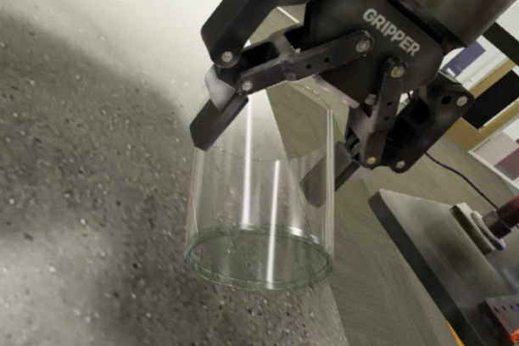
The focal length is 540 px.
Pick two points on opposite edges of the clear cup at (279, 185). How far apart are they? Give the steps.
Physical span ~ 7.4 cm
Endpoints: (190, 184), (334, 187)
Apparent span = sqrt((334 - 190)**2 + (187 - 184)**2) = 144 px
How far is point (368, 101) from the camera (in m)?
0.28
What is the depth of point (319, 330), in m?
0.37
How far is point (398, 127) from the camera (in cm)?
31.9
